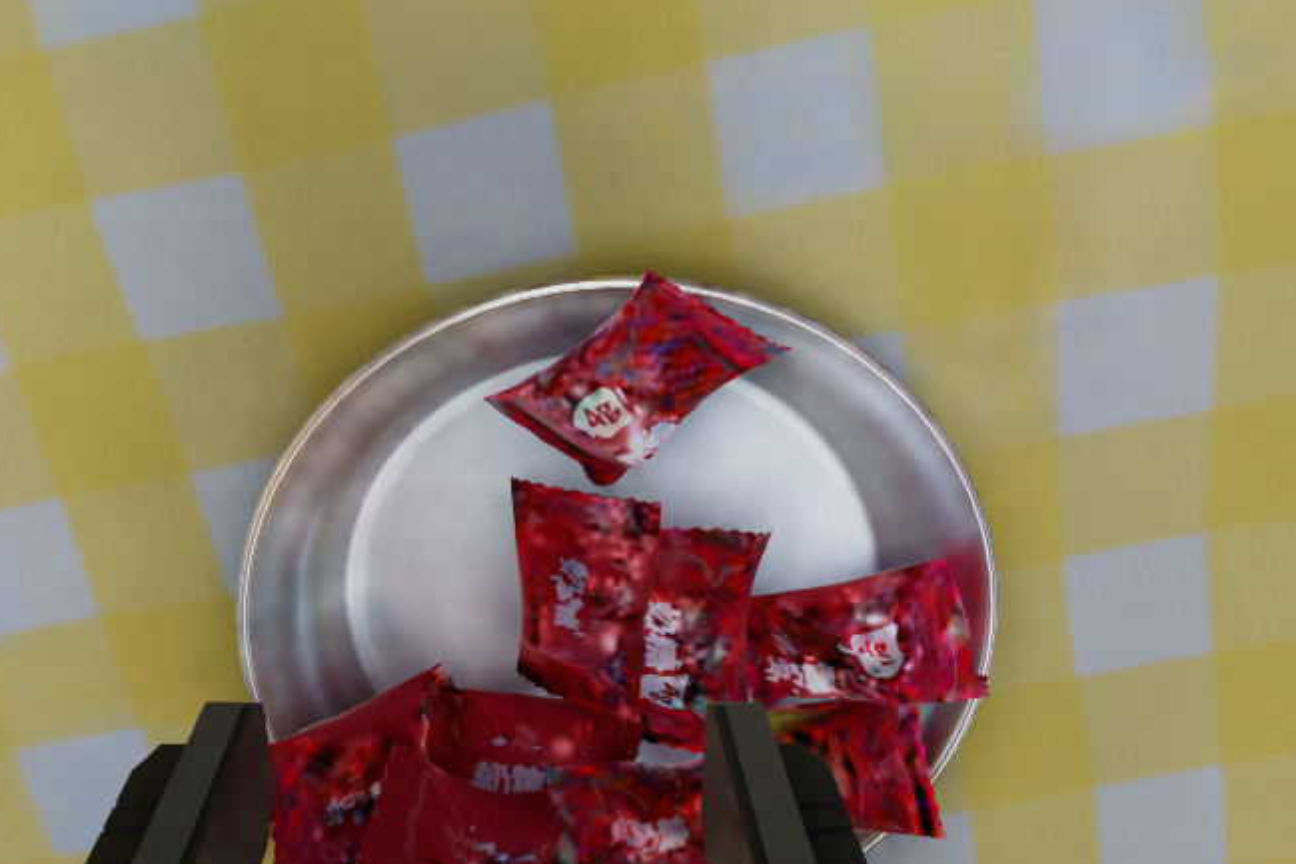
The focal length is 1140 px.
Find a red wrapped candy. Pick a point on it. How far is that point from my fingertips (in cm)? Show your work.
Where the fingertips would meet: pixel (485, 770), depth ≈ 15.0 cm
Red wrapped candy: pixel (568, 593), depth ≈ 20.8 cm
Ahead = object depth - fingertip depth = 20.8 - 15.0 = 5.8 cm
Right of the fingertips ≈ 1.3 cm
Down from the fingertips ≈ -0.9 cm
Total distance = √(ahead² + right² + down²) = √(5.8² + 1.3² + (-0.9)²) = 6.0 cm
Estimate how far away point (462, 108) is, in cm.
19.6
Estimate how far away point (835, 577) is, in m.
0.221
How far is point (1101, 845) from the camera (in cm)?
24.3
